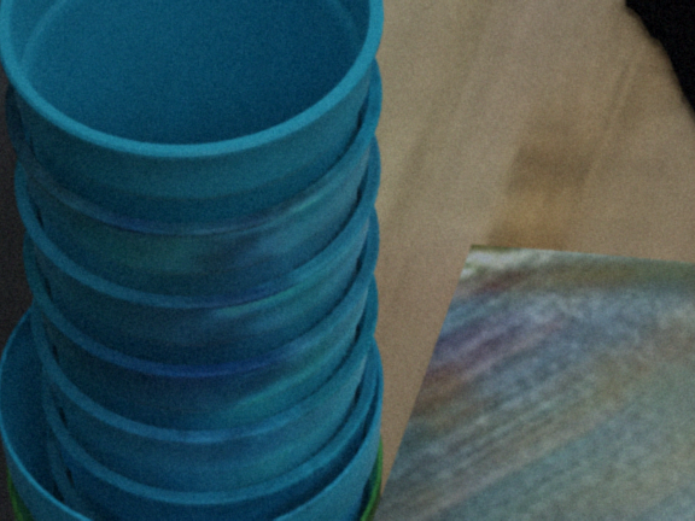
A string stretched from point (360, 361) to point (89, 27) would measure 0.092 metres.
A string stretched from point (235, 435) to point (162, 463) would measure 0.020 metres.
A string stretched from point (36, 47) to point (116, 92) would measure 0.037 metres.
